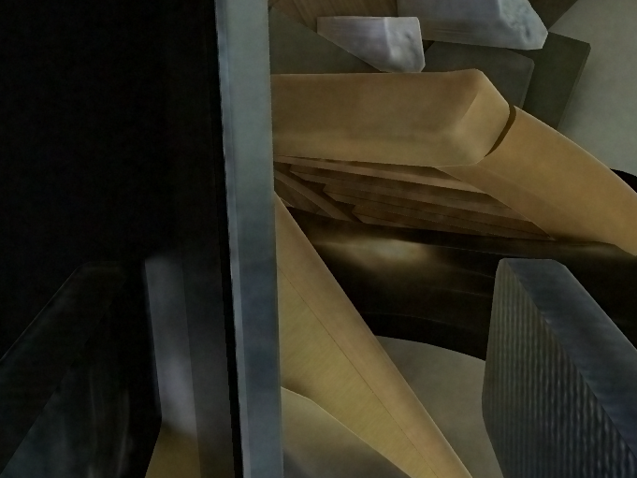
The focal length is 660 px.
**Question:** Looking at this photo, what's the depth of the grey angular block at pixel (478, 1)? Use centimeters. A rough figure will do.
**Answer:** 112 centimeters.

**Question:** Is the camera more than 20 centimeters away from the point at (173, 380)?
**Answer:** No.

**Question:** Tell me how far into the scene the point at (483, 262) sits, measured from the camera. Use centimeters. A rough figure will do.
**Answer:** 48 centimeters.

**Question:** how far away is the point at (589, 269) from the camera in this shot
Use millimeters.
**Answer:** 417 millimeters.

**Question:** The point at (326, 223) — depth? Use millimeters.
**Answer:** 545 millimeters.

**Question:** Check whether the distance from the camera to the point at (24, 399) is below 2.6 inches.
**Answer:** Yes.

